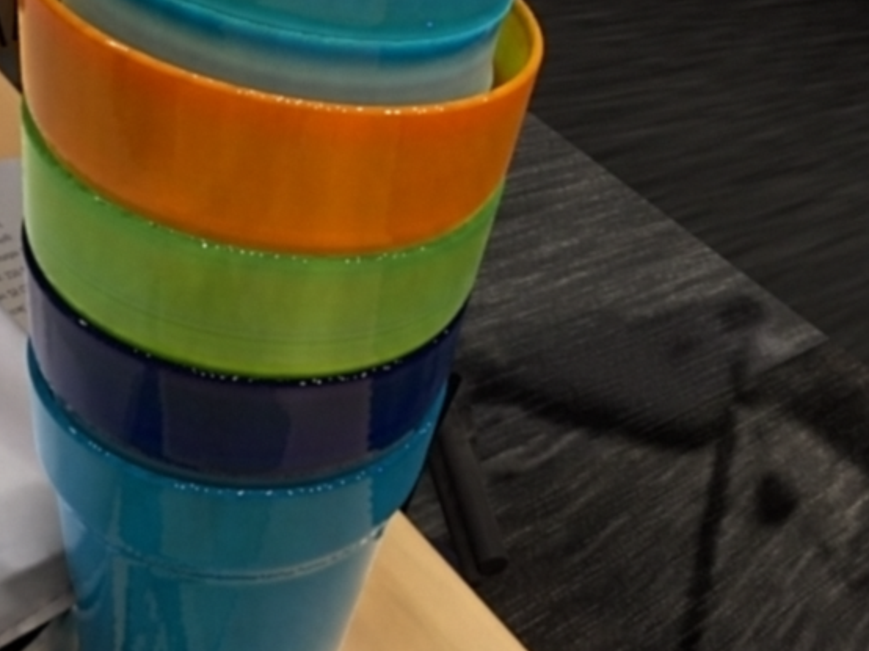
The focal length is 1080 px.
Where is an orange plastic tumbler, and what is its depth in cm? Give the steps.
Location: (342, 160)
Endpoints: (20, 44), (512, 149)
Size in pixels = √((512 - 20)² + (149 - 44)²) = 503 px
True size ≈ 7.8 cm
Distance from the camera = focal length · true size / size in pixels = 1080 · 7.8 / 503 = 16.7 cm
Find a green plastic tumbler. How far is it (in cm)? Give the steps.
Location: (146, 289)
Endpoints: (23, 215), (468, 293)
Size in pixels = √((468 - 23)² + (293 - 215)²) = 452 px
True size ≈ 7.8 cm
Distance from the camera = focal length · true size / size in pixels = 1080 · 7.8 / 452 = 18.6 cm
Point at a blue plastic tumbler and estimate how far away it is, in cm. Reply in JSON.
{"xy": [275, 571], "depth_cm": 22.5}
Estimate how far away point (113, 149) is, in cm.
16.3
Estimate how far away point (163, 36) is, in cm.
15.6
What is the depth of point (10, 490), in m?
0.263
